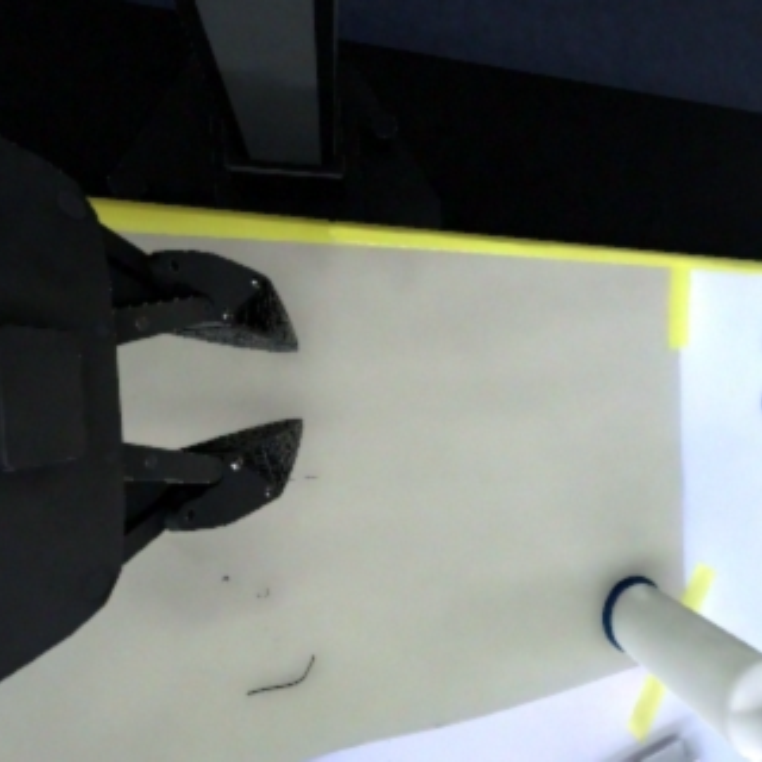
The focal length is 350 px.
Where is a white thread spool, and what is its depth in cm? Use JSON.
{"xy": [734, 706], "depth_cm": 18.8}
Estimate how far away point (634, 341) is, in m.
0.29
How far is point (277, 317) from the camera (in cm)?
16.0
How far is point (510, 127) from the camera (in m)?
1.11
